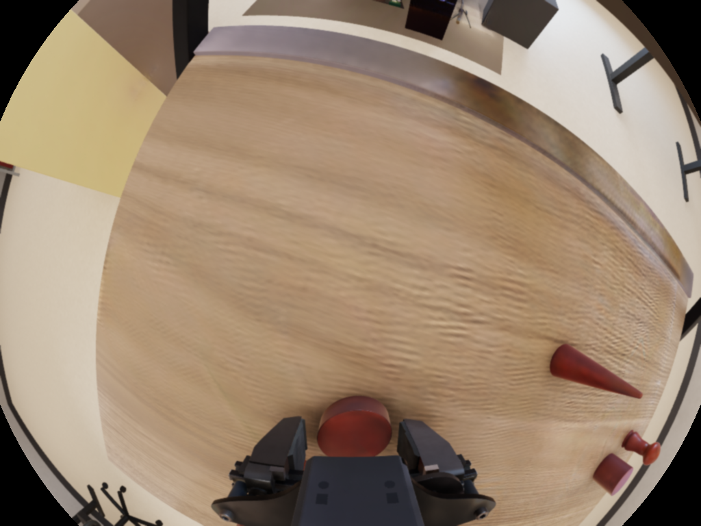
**Question:** Estimate depth: point (x=259, y=230). Report lengths in millimetres.
**Answer:** About 136 mm

**Question:** Measured from the camera, is point (x=600, y=292) farther than point (x=404, y=427)? Yes or no?
**Answer:** Yes

**Question:** Range to the smooth pointed cone at pixel (x=566, y=364), in millimetres?
**Answer:** About 117 mm

**Question:** Looking at this photo, is point (x=341, y=143) or point (x=401, y=436) farther from where the picture was taken?
**Answer:** Point (x=341, y=143)

